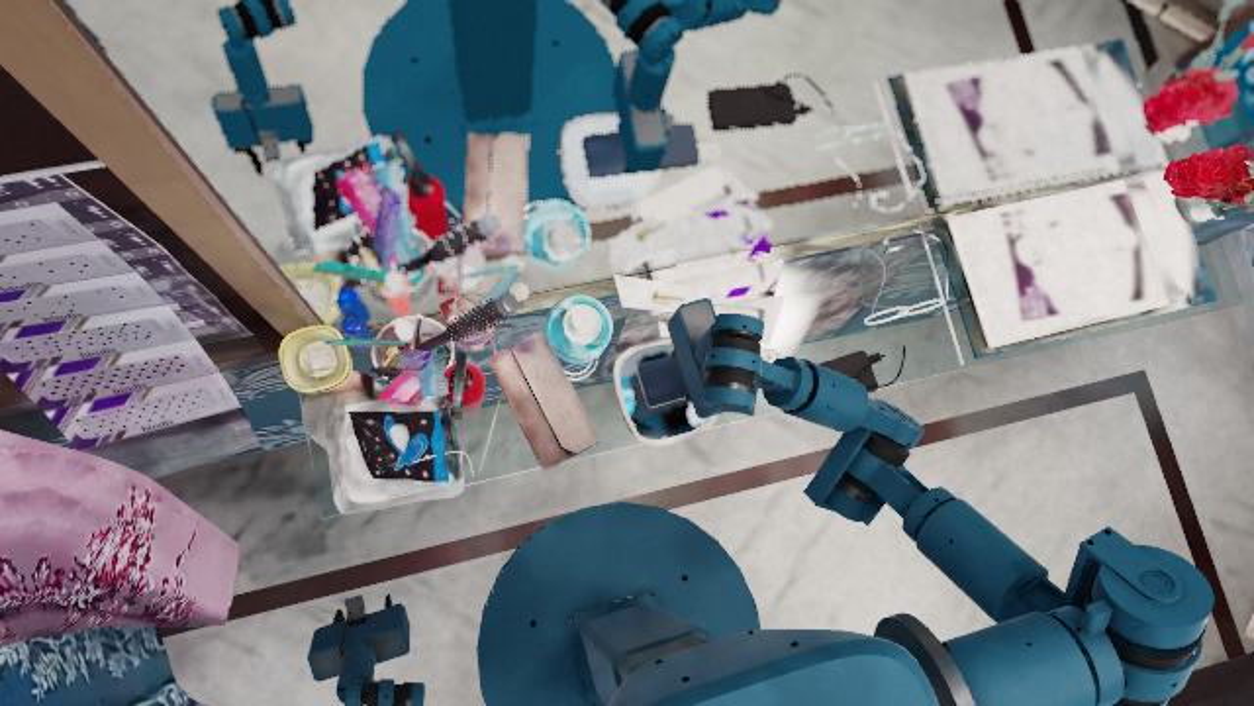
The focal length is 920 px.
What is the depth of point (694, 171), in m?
1.03
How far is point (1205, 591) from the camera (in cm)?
82.7
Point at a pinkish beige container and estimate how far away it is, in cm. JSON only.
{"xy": [563, 430], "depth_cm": 130.7}
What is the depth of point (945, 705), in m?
0.79
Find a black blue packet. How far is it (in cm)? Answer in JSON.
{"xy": [379, 436], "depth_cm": 124.0}
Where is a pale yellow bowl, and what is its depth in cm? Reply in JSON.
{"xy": [324, 359], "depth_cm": 125.7}
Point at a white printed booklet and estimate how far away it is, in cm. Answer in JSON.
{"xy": [1002, 301], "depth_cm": 143.8}
